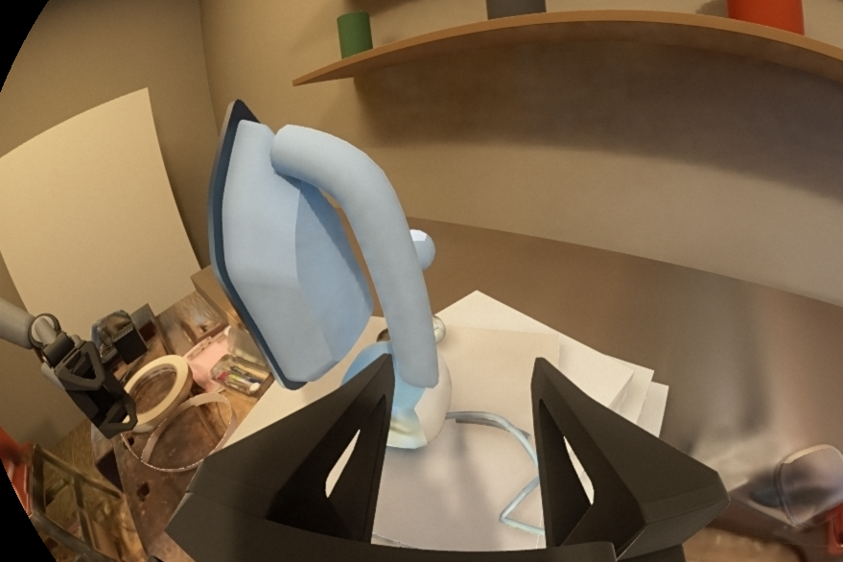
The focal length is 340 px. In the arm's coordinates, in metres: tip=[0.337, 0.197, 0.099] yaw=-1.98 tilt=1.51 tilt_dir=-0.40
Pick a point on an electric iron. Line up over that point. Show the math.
Electric iron: pixel (252, 186)
Spot straight below the gripper: (484, 518)
Offset right in the image ≈ -0.116 m
Offset up in the image ≈ 0.082 m
Image right, in the arm's axes = (cos(yaw), sin(yaw)) = (cos(-1.98), sin(-1.98)) = (-0.398, -0.917)
Image up, in the arm's axes = (-sin(yaw), cos(yaw)) = (0.917, -0.398)
Move = offset right × image right + offset up × image up = -0.116 × (-0.398, -0.917) + 0.082 × (0.917, -0.398) = (0.121, 0.074) m
Target = tip + move = (0.337, 0.197) + (0.121, 0.074) = (0.458, 0.271) m
Distance to move = √(0.121² + 0.074²) = 0.142 m
Lined up to begin with (within 0.02 m)? 0.142 ≥ 0.02, so no
